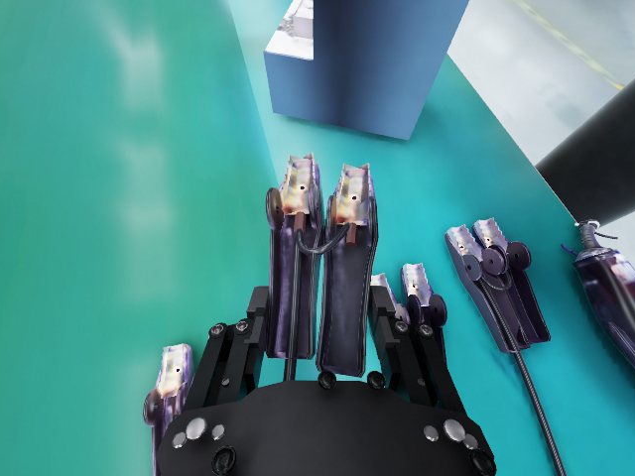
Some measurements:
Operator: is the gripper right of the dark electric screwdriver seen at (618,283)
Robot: no
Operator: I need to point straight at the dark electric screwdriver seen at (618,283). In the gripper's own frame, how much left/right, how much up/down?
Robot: 25.0 cm right, 4.6 cm down
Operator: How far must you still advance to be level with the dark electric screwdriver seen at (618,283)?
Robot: approx. 6.7 cm
